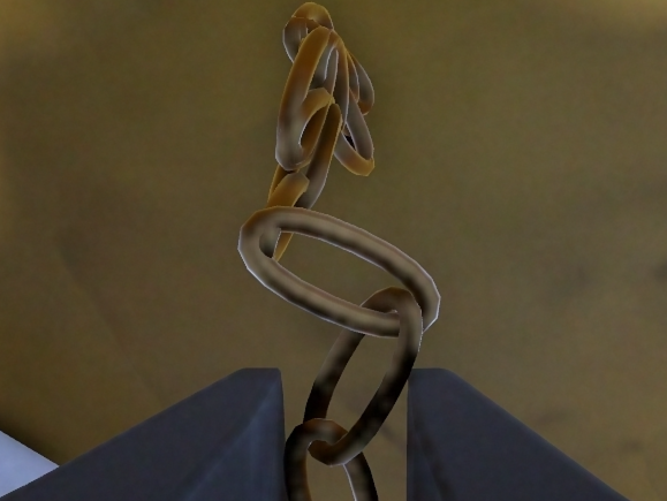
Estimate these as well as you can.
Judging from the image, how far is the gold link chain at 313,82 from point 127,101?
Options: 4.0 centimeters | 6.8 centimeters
6.8 centimeters
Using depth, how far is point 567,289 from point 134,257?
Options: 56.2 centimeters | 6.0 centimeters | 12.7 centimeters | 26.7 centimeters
6.0 centimeters
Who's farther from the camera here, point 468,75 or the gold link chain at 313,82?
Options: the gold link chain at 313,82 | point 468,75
point 468,75
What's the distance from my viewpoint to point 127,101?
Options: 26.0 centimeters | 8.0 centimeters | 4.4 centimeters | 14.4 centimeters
14.4 centimeters
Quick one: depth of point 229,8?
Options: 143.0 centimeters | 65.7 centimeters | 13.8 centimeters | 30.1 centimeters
13.8 centimeters
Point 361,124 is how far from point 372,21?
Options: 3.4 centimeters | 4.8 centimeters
4.8 centimeters
